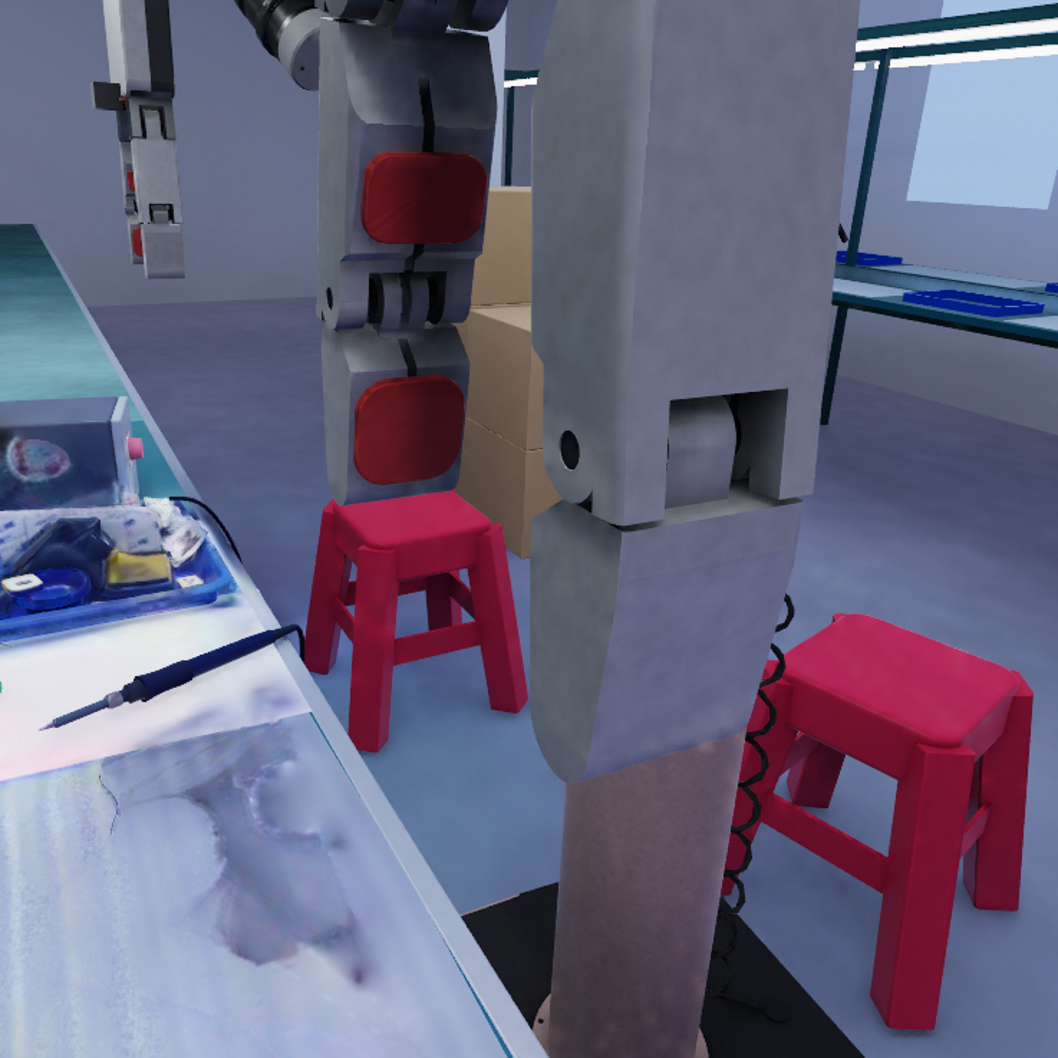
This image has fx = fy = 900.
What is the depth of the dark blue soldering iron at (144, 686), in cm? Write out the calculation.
Physical size ≈ 19.2 cm
Endpoints: (56, 727), (269, 630)
Size in the image = √((269 − 56)² + (727 − 630)²) = 234 px
Depth = focal length × physical size / size in the image = 900 × 19.2 / 234 = 73.8 cm
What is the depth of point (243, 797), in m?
0.621
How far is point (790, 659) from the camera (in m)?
1.393
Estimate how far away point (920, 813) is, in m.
1.219
